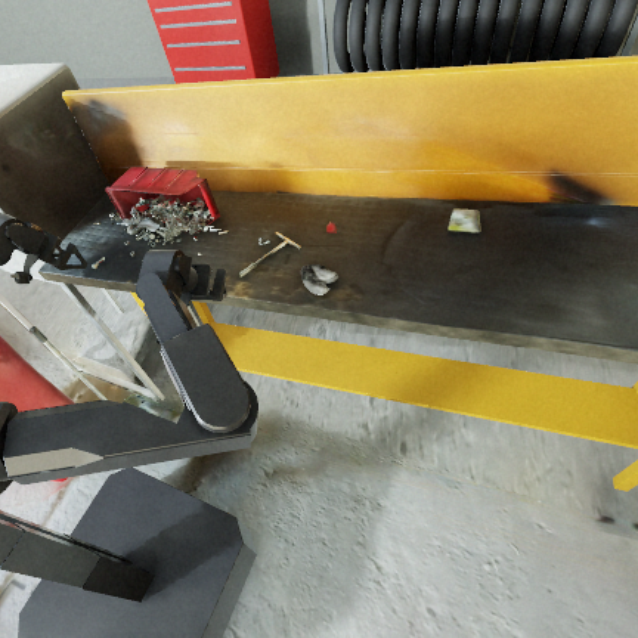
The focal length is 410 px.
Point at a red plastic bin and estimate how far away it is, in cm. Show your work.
Location: (180, 180)
Opposite edges: (106, 190), (213, 198)
Span in pixels = √((213 - 106)² + (198 - 190)²) = 107 px
Actual span ≈ 32.1 cm
Depth = focal length · actual span / span in pixels = 410 · 32.1 / 107 = 123.0 cm
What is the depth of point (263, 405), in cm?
195.7
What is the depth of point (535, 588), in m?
1.355
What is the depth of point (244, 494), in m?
1.718
